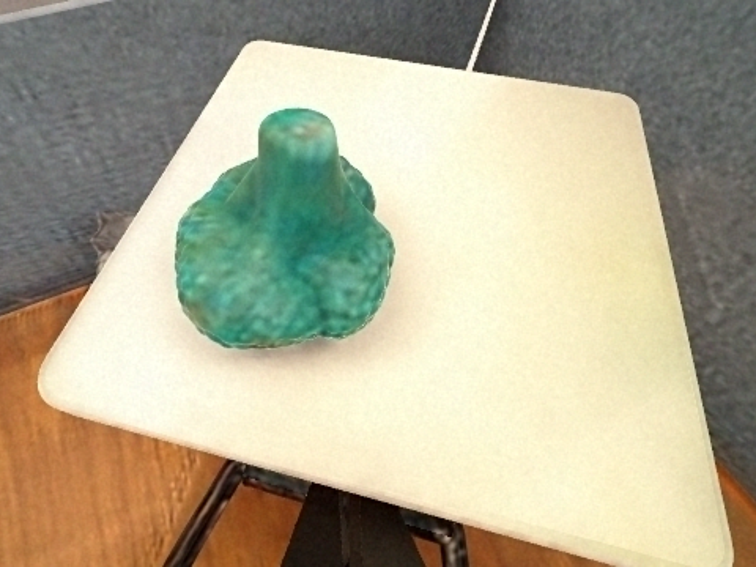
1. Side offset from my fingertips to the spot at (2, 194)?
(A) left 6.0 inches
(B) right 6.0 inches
A
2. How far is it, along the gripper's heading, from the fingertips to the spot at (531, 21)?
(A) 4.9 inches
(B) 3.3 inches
A
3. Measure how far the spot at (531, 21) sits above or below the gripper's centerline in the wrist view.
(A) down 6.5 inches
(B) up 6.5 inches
B
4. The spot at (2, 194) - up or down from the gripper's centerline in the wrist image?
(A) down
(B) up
B
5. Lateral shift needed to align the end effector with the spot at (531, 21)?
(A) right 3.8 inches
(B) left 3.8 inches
A
